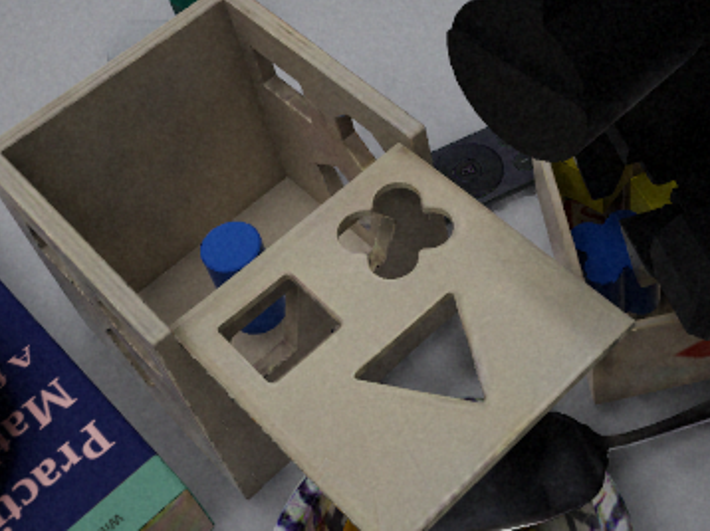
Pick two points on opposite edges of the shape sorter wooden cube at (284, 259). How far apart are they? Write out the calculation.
True size ≈ 17.2 cm
Edge pixels: (148, 393), (422, 125)
Apparent size = √((422 - 148)² + (393 - 125)²) = 383 px
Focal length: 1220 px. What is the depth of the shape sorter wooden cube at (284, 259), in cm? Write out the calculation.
Depth = focal length · true size / apparent size = 1220 · 17.2 / 383 = 54.8 cm
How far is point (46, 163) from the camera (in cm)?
54.0
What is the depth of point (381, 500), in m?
0.411
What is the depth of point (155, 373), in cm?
50.7
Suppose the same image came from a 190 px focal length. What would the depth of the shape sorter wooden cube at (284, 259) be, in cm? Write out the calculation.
Depth = focal length · true size / apparent size = 190 · 17.2 / 383 = 8.5 cm
